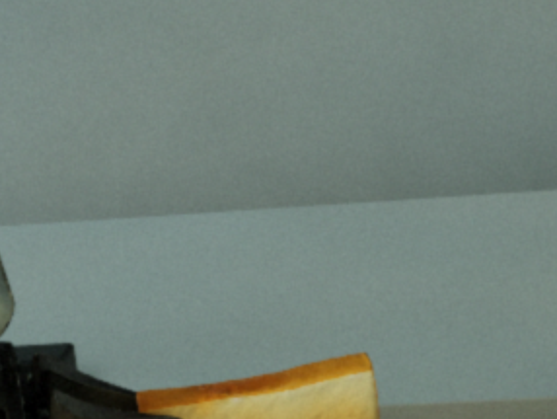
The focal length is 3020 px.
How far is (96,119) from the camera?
2810 millimetres

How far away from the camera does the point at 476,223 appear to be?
267.8 centimetres

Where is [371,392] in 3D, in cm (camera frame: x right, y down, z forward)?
(4.4, 8.7, 143.9)

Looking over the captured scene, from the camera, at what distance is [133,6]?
277.3cm

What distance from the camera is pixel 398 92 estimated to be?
275.4 cm

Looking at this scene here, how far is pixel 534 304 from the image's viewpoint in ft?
7.99

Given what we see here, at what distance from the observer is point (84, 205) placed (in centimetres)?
283.6

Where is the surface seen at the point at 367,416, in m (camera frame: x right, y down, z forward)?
(0.042, 0.099, 1.444)

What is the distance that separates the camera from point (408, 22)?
8.971ft

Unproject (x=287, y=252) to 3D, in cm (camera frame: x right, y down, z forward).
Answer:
(0.8, 3.8, 265.9)

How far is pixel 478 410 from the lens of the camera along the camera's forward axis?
223.4cm

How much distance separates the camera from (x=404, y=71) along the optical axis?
2748mm
